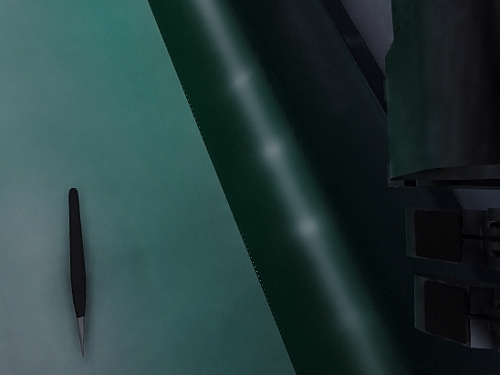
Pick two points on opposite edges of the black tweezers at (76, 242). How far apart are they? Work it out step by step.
Physical size ≈ 10.8 cm
Edge pixels: (75, 188), (79, 338)
Apparent size = √((79 − 75)² + (338 − 188)²) = 150 px
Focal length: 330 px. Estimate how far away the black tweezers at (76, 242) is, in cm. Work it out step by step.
Distance from the camera = focal length × physical size ÷ apparent size = 330 × 10.8 ÷ 150 = 23.8 cm
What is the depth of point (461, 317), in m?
0.130
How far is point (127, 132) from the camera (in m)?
0.310
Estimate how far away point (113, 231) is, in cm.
27.0
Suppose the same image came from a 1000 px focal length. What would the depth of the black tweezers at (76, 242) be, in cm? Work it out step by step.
Distance from the camera = focal length × physical size ÷ apparent size = 1000 × 10.8 ÷ 150 = 72.0 cm
